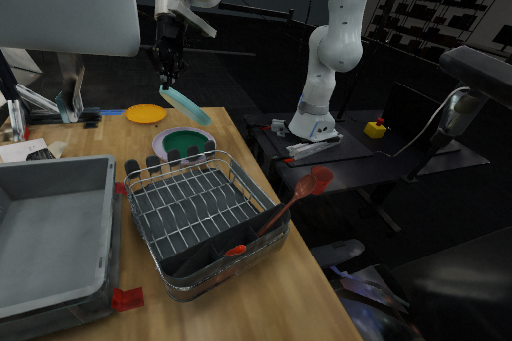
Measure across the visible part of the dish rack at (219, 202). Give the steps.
Physical size ≈ 33.3 cm
Opposite edges: (143, 238), (255, 182)
Apparent size = √((255 - 143)² + (238 - 182)²) = 125 px
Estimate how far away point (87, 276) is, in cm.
51.5
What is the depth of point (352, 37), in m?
0.69
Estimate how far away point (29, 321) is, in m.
0.41
